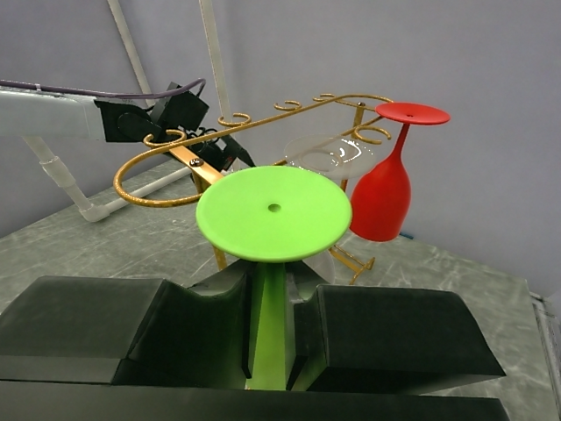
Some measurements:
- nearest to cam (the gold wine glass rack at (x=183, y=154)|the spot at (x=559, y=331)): gold wine glass rack at (x=183, y=154)
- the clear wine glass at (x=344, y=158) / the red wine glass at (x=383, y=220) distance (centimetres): 17.3
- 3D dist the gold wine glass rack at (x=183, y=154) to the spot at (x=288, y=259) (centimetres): 13.8
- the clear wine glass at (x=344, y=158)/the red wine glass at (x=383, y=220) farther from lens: red wine glass
